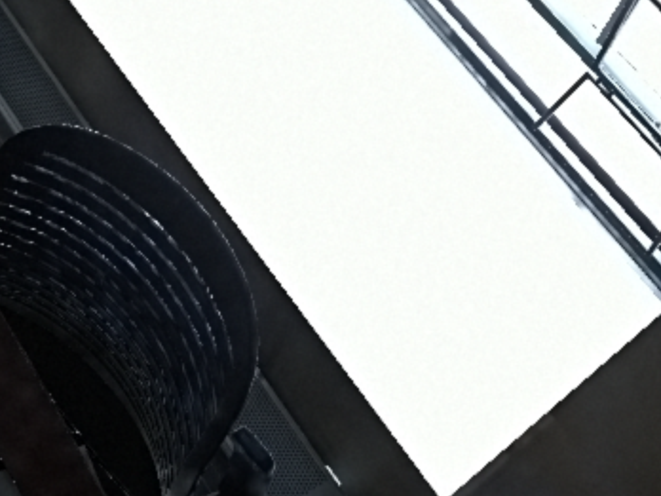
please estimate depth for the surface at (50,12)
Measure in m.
1.6 m
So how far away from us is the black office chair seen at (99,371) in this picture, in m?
1.5 m
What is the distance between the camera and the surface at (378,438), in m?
1.3 m
